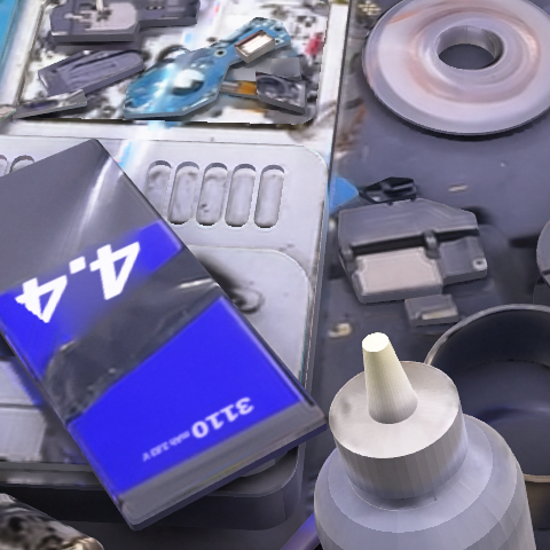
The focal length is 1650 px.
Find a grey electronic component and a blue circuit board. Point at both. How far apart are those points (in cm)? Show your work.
Grey electronic component: at (424, 254), depth ≈ 38.1 cm
Blue circuit board: at (162, 96), depth ≈ 41.1 cm
Difference across the image ≈ 7.4 cm
Depth difference = 41.1 - 38.1 = 3.0 cm
Distance = sqrt(difference across the image^2 + depth difference^2) = sqrt(7.4^2 + 3.0^2) = 8.0 cm
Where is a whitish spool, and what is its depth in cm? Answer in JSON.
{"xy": [438, 25], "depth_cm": 42.4}
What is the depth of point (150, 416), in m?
0.335
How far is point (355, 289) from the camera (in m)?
0.377
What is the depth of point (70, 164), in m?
0.382
